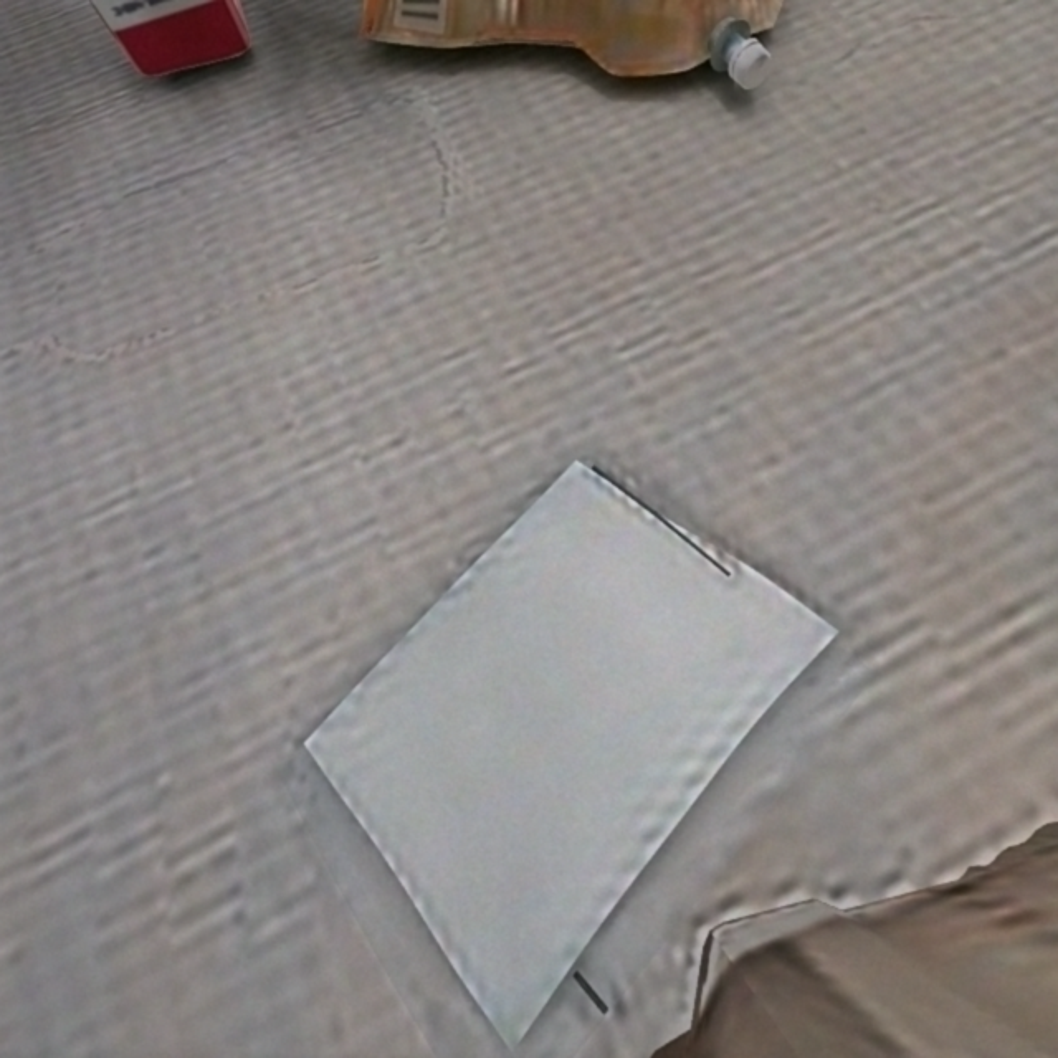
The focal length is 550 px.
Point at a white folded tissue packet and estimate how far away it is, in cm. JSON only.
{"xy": [491, 825], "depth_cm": 14.9}
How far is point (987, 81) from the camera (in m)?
0.23
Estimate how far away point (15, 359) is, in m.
0.22
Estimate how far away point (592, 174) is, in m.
0.23
